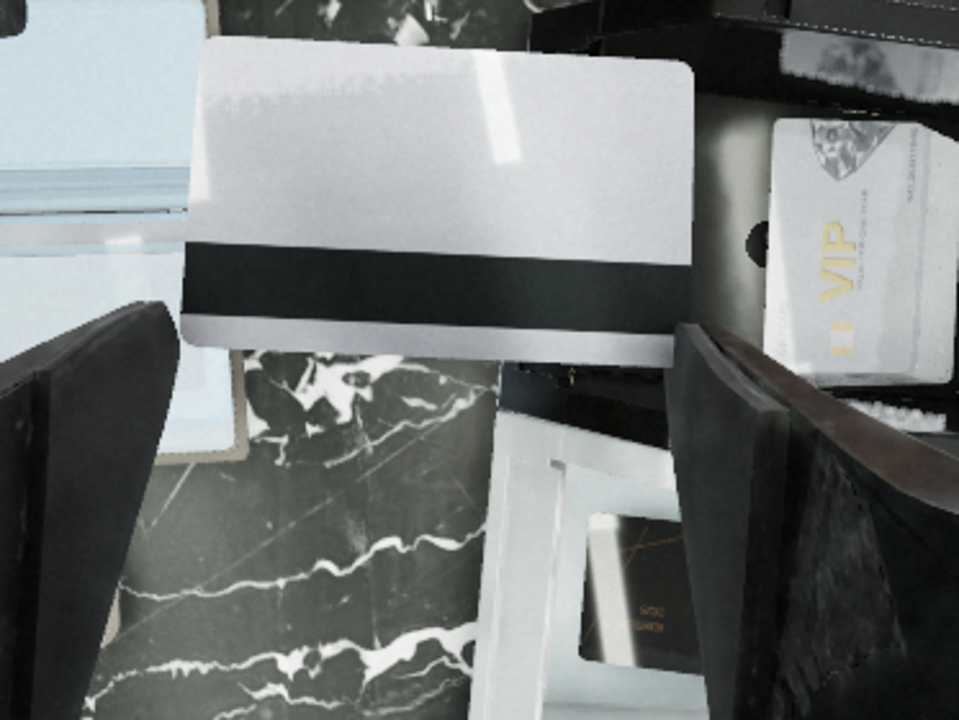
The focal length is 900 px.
Q1. What's the silver card at (824,168)'s width? (in metres) Round it.
A1. 0.05 m.

Q2. If you measured the silver card at (824,168) with a tape, what would you get along its longest side? (in metres) Round it.
A2. 0.09 m.

Q3. Camera-to-silver card at (824,168) range? (in metres) Round it.
A3. 0.30 m.

